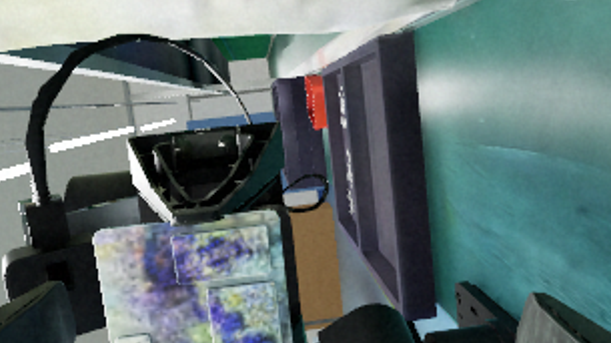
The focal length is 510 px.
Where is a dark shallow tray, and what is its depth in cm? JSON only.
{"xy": [395, 191], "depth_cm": 62.0}
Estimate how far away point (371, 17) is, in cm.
39.1
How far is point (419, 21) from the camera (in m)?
0.57
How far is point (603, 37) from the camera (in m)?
0.28
